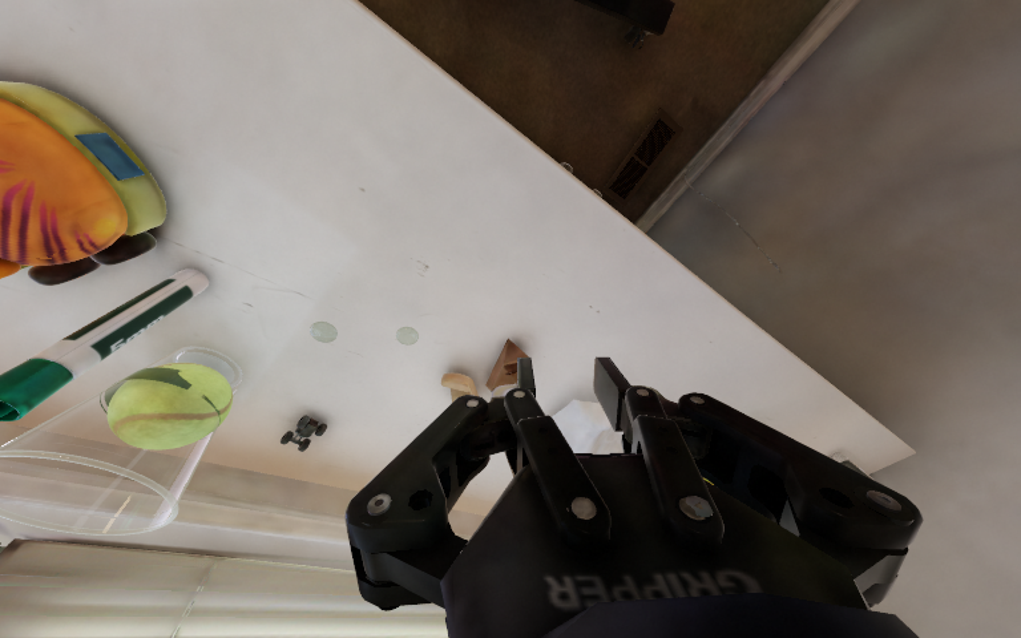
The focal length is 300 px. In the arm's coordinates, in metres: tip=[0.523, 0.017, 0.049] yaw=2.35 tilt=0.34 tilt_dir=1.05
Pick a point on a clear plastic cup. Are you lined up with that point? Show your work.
Clear plastic cup: pixel (134, 422)
Where the gripper would land: (533, 285)
Gap right in the picture ≈ -0.259 m
Gap up in the picture ≈ -0.035 m
Picture right, in the arm's axes = (cos(yaw), sin(yaw)) = (cos(2.35), sin(2.35)) = (-0.703, 0.711)
Picture up, in the arm's axes = (-sin(yaw), cos(yaw)) = (-0.711, -0.703)
Move = gap right × picture right + gap up × picture up = -0.259 × (-0.703, 0.711) + (-0.035) × (-0.711, -0.703) = (0.207, -0.160) m
Target = tip + move = (0.523, 0.017) + (0.207, -0.160) = (0.730, -0.143) m
Length of the move = √(0.207² + (-0.160)²) = 0.262 m
Lined up (within 0.02 m)? 0.262 ≥ 0.02, so no
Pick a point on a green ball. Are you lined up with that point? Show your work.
Green ball: pixel (225, 403)
Where the gripper would land: (533, 285)
Gap right in the picture ≈ -0.252 m
Gap up in the picture ≈ -0.070 m
Picture right, in the arm's axes = (cos(yaw), sin(yaw)) = (cos(2.35), sin(2.35)) = (-0.703, 0.711)
Picture up, in the arm's axes = (-sin(yaw), cos(yaw)) = (-0.711, -0.703)
Move = gap right × picture right + gap up × picture up = -0.252 × (-0.703, 0.711) + (-0.070) × (-0.711, -0.703) = (0.227, -0.130) m
Target = tip + move = (0.523, 0.017) + (0.227, -0.130) = (0.750, -0.113) m
Length of the move = √(0.227² + (-0.130)²) = 0.262 m
Lined up (within 0.02 m)? 0.262 ≥ 0.02, so no
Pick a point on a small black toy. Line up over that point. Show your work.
Small black toy: pixel (303, 424)
Where the gripper would land: (533, 285)
Gap right in the picture ≈ -0.226 m
Gap up in the picture ≈ -0.134 m
Picture right, in the arm's axes = (cos(yaw), sin(yaw)) = (cos(2.35), sin(2.35)) = (-0.703, 0.711)
Picture up, in the arm's axes = (-sin(yaw), cos(yaw)) = (-0.711, -0.703)
Move = gap right × picture right + gap up × picture up = -0.226 × (-0.703, 0.711) + (-0.134) × (-0.711, -0.703) = (0.254, -0.066) m
Target = tip + move = (0.523, 0.017) + (0.254, -0.066) = (0.777, -0.049) m
Length of the move = √(0.254² + (-0.066)²) = 0.262 m
Already lined up (within 0.02 m)? 0.262 ≥ 0.02, so no
